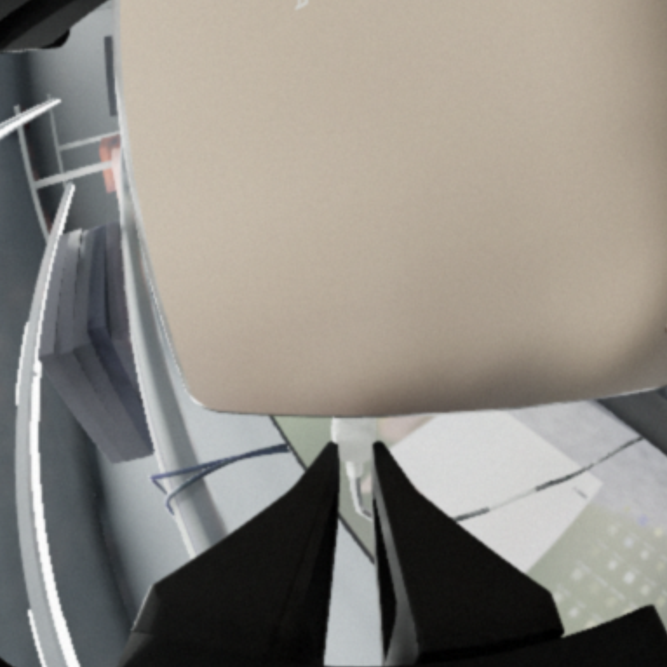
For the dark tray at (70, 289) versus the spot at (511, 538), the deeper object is the dark tray at (70, 289).
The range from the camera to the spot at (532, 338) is 7.9 cm.
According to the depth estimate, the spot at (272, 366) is 8.5 cm from the camera.
